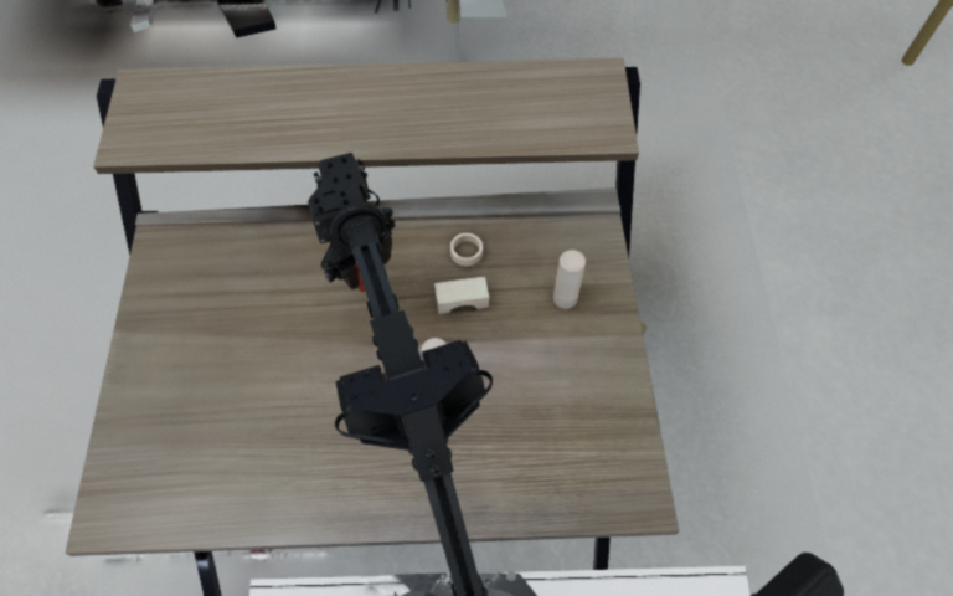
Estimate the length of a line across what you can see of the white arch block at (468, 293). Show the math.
Real span ≈ 6.0 cm
Edge pixels: (437, 298), (487, 291)
Span in pixels = √((487 − 437)² + (298 − 291)²) = 50 px
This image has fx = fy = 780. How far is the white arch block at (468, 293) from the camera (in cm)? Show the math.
Depth = focal length × real span ÷ span in pixels = 780 × 6.0 ÷ 50 = 93.6 cm
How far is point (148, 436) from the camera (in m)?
0.860
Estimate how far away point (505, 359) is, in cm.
90.7
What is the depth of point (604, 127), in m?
0.912
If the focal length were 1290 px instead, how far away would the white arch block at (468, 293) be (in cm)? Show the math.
Depth = focal length × real span ÷ span in pixels = 1290 × 6.0 ÷ 50 = 154.8 cm
